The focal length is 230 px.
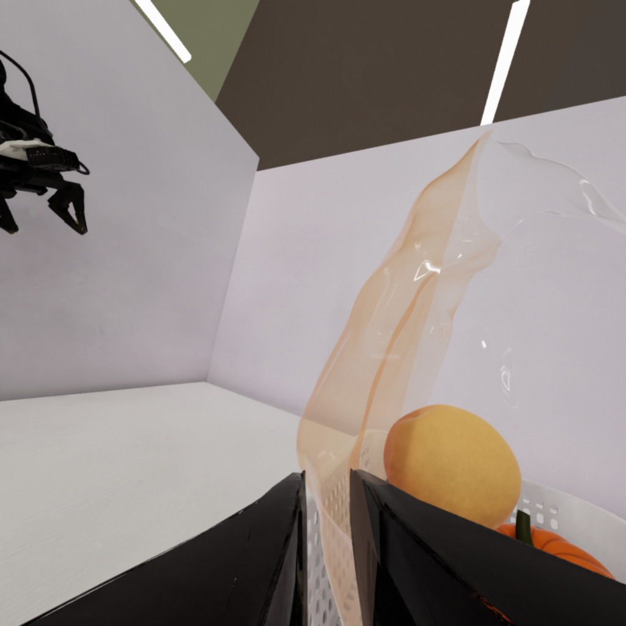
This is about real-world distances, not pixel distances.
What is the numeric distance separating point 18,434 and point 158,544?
0.329 metres

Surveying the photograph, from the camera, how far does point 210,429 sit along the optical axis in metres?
0.480

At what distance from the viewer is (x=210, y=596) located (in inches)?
0.71

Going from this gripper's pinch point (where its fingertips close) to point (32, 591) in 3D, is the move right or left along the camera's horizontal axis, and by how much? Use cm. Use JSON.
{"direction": "left", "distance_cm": 21.6}

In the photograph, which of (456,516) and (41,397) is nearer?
(456,516)

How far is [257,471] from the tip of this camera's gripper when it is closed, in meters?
0.369

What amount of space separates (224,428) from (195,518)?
0.246 m

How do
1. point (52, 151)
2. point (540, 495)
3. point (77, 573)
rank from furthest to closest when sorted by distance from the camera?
point (52, 151) → point (540, 495) → point (77, 573)

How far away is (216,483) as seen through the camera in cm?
32.1

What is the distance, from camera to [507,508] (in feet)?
0.401

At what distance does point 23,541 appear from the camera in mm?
203

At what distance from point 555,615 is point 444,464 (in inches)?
5.61

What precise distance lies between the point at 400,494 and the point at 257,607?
3.7cm

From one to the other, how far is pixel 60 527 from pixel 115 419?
0.270 metres

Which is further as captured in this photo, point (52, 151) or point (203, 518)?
point (52, 151)

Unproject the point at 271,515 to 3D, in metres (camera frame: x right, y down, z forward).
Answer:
(-0.006, 0.031, 0.035)

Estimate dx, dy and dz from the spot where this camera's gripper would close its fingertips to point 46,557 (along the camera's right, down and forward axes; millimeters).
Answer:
(-233, 153, 125)

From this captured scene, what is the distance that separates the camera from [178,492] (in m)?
0.293

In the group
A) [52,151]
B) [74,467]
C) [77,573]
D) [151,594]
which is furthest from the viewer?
[52,151]

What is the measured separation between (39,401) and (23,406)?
31 millimetres

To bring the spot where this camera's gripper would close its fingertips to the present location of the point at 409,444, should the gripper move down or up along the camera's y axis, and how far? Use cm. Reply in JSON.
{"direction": "down", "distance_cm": 2.8}

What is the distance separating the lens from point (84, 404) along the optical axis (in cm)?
48.7

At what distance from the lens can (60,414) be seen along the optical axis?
427 millimetres

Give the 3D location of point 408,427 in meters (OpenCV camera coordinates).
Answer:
(0.065, 0.078, 0.156)

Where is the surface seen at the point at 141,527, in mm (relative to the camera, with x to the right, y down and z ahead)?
(-179, 224, 237)

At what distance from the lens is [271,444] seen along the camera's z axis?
46.3 cm

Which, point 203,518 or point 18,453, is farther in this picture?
point 18,453
